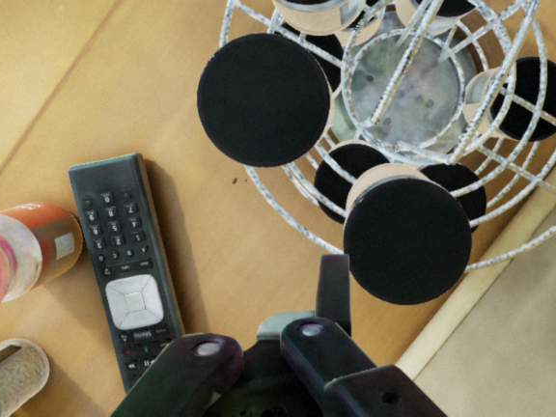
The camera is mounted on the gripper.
Distance of the red capped bottle at (25,232) from the lens? (Unit: millimetres) Reply in plain English. It's roughly 393 mm from the lens.
How far apart are the fingertips and the spice bottle at (6,378)? (Unit: millimetres) Reply in plain English. I'd put it at 365 mm.
Tell me how far the end effector's fingertips are from the black remote control. (Unit: millimetres) Reply in plain English. I estimate 317 mm.
